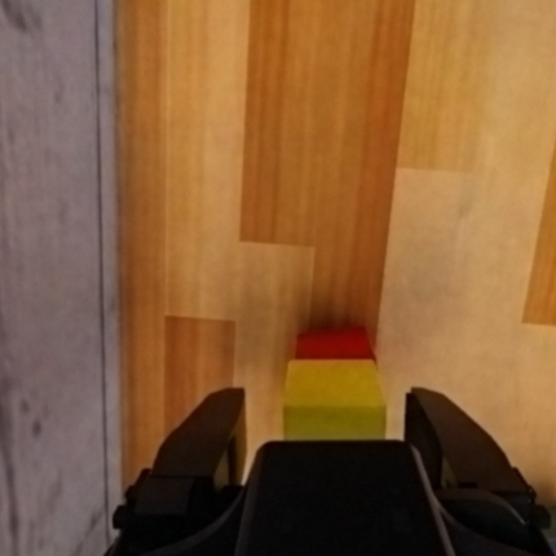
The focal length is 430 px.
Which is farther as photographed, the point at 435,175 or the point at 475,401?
the point at 475,401

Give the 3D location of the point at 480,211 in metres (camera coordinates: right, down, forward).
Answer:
(0.080, -0.027, 0.161)

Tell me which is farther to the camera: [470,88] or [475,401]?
[475,401]

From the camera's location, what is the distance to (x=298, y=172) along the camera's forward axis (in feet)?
0.539

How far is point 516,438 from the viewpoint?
187 mm

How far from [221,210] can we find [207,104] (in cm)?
4.0

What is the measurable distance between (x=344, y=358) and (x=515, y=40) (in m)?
0.131

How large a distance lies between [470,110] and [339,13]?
0.060 m

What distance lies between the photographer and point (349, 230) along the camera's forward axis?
16.9cm

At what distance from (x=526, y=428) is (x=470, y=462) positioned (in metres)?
0.108

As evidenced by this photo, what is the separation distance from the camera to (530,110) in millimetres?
149

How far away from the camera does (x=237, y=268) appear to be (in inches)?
6.99

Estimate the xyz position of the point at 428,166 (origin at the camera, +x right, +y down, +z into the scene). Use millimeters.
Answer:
(59, -44, 158)

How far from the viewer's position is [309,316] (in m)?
0.180

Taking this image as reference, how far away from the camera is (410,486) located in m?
0.066

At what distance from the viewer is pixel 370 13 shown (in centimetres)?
14.6
